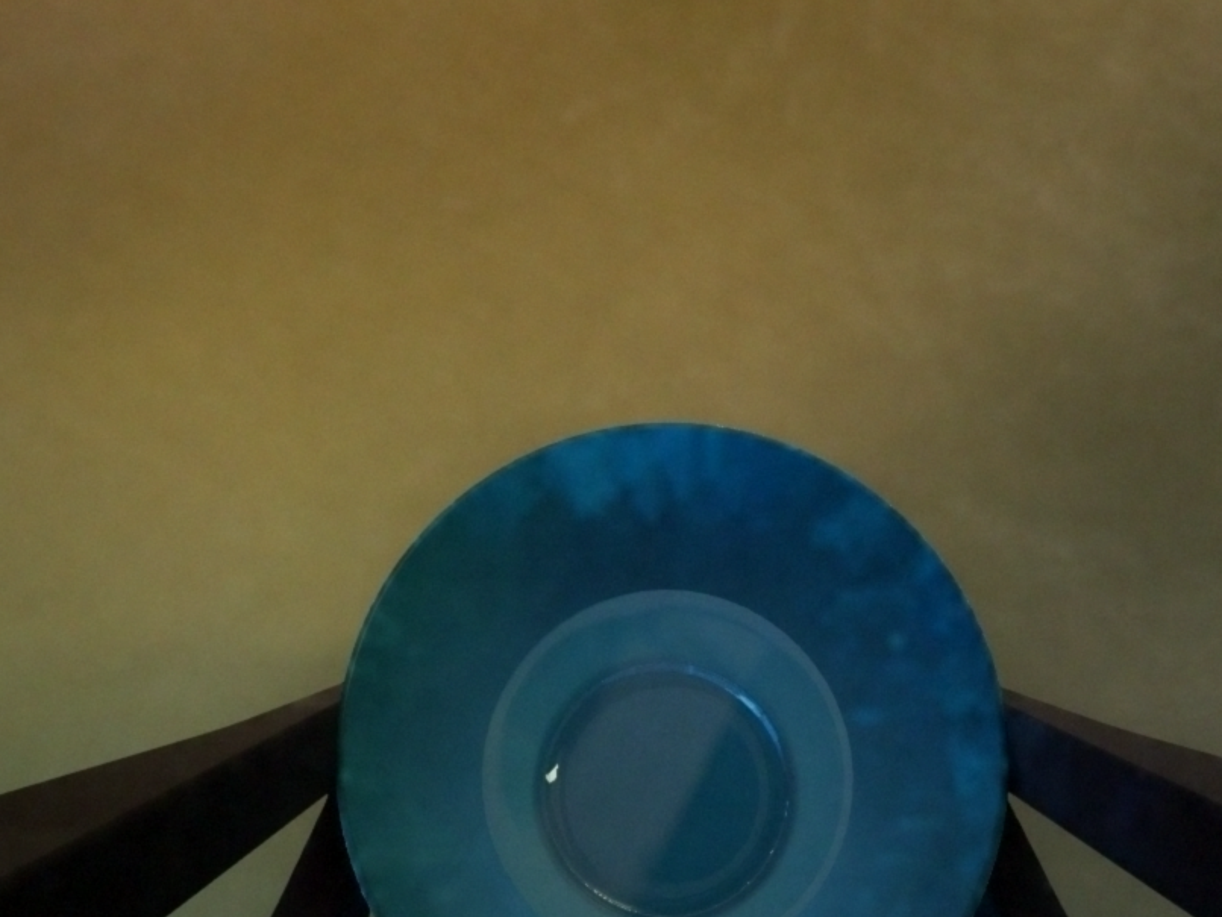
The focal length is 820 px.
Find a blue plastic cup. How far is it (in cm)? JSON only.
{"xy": [681, 693], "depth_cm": 13.8}
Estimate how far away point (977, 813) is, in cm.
9.2
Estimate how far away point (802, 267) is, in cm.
21.6
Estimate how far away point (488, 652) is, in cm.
12.9
